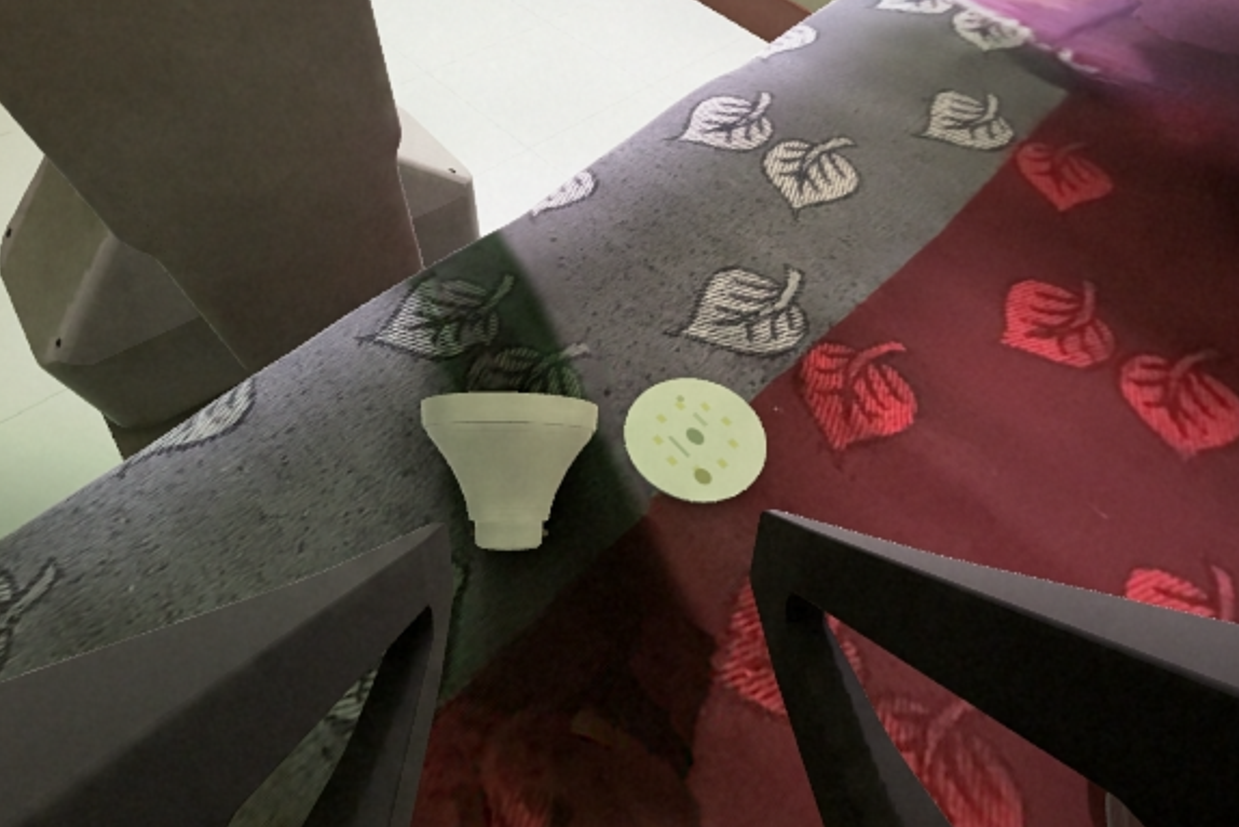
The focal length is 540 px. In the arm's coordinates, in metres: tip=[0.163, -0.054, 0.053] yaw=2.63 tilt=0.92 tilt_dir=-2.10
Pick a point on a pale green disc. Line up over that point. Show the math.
Pale green disc: pixel (687, 463)
Spot straight below the gripper: (576, 644)
Error right in the picture ≈ 0.044 m
Error up in the picture ≈ 0.067 m
Picture right, in the arm's axes = (cos(yaw), sin(yaw)) = (cos(2.63), sin(2.63)) = (-0.872, 0.490)
Picture up, in the arm's axes = (-sin(yaw), cos(yaw)) = (-0.490, -0.872)
Move = error right × picture right + error up × picture up = 0.044 × (-0.872, 0.490) + 0.067 × (-0.490, -0.872) = (-0.071, -0.037) m
New position = tip + move = (0.163, -0.054) + (-0.071, -0.037) = (0.092, -0.091) m
Length of the move = √((-0.071)² + (-0.037)²) = 0.080 m
Lined up before the move (within 0.02 m)? 0.080 ≥ 0.02, so no
